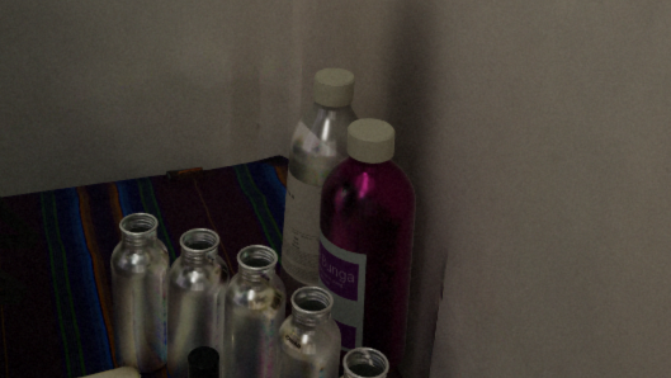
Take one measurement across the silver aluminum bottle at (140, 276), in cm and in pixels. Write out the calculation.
Actual size ~ 15.5 cm
Endpoints: (140, 213), (140, 372)
Size in pixels = 372 - 213 = 159 px
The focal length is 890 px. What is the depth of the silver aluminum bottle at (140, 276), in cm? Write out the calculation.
Depth = focal length * actual size / size in pixels = 890 * 15.5 / 159 = 86.8 cm
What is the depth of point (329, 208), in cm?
80.1
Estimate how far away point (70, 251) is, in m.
1.029
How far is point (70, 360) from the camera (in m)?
0.868
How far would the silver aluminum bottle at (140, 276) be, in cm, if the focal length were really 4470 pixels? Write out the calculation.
Depth = focal length * actual size / size in pixels = 4470 * 15.5 / 159 = 435.8 cm
